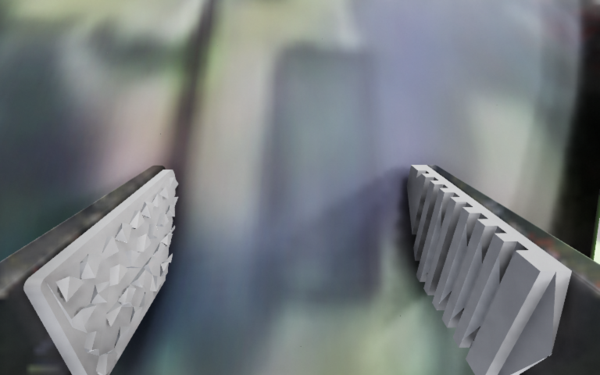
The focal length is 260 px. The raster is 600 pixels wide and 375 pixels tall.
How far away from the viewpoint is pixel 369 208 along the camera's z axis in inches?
2.63

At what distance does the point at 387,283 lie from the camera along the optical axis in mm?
63

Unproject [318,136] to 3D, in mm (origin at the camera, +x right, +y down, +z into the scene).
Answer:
(5, -14, 71)

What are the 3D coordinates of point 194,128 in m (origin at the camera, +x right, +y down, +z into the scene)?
(-0.029, -0.016, 0.070)

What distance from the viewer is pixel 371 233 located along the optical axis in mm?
65

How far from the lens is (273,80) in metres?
0.076

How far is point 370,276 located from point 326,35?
0.073 m

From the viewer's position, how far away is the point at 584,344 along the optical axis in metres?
0.030

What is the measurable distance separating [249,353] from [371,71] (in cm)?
8.2

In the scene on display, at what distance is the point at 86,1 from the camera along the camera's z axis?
0.083 metres

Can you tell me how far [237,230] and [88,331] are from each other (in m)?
0.032

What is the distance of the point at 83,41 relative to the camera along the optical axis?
0.254ft

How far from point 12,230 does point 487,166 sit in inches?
4.79

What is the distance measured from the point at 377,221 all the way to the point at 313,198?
0.057ft

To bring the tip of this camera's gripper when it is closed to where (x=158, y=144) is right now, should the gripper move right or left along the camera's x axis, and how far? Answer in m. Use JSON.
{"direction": "left", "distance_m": 0.037}

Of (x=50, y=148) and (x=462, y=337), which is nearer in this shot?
(x=462, y=337)

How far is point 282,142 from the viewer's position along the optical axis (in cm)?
7.0

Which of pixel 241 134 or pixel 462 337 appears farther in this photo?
pixel 241 134

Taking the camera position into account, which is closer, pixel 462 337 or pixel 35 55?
pixel 462 337

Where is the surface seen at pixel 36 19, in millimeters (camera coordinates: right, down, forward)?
(-82, -52, 80)

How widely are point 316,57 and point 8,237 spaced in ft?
0.302

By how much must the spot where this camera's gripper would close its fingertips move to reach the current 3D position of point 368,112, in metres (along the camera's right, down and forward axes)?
(0.021, -0.027, 0.004)

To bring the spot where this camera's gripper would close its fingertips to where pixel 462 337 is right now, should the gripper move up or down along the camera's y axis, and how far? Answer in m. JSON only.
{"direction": "down", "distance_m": 0.022}

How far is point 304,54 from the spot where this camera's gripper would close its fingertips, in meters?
0.047

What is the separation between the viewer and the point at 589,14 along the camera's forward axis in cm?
9.3
